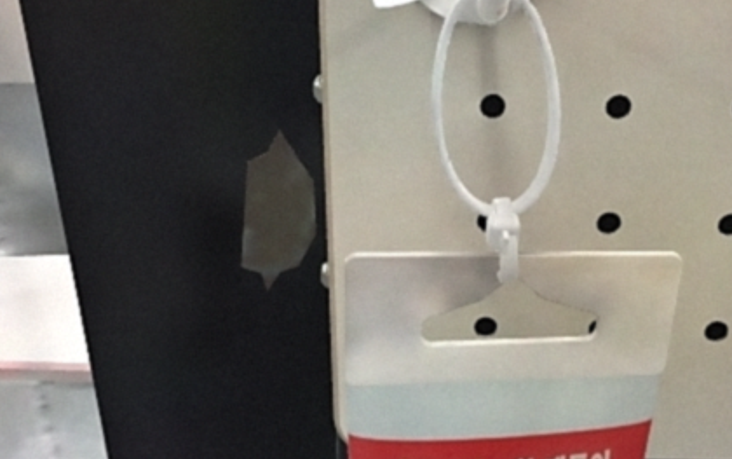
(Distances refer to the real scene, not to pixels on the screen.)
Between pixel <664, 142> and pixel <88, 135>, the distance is 7.9 inches.
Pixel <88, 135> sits 13.2 inches from the camera.
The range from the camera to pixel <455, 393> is 5.8 inches.
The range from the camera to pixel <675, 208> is 9.0 inches.
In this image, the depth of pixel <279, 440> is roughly 15.6 inches.
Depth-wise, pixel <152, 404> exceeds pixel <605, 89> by 6.8 inches.
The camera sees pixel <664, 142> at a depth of 8.8 inches.
